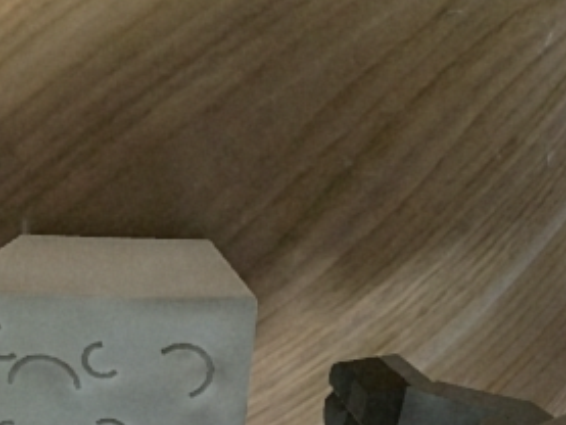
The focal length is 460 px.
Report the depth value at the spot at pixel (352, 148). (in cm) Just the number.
13.6
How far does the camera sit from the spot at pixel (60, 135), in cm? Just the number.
11.0
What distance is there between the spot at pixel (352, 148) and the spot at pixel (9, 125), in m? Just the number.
0.098
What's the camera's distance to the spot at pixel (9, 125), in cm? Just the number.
10.5
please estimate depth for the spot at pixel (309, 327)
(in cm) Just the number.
13.9
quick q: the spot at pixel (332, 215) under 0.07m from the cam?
no
